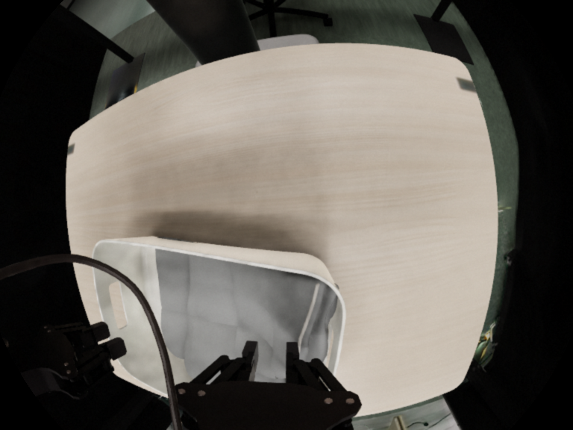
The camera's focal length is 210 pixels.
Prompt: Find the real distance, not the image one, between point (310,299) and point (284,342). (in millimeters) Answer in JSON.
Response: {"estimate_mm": 59}

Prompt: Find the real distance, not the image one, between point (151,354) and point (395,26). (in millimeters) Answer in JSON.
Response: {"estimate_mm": 1600}

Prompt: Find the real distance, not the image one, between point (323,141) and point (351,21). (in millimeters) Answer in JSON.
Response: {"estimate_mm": 1154}

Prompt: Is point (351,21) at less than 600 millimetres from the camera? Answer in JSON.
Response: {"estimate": false}

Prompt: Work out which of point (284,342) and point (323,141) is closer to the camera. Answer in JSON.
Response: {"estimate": "point (284,342)"}

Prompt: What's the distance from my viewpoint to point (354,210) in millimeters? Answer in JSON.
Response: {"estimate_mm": 232}

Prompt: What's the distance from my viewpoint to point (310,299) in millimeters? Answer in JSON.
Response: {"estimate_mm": 144}

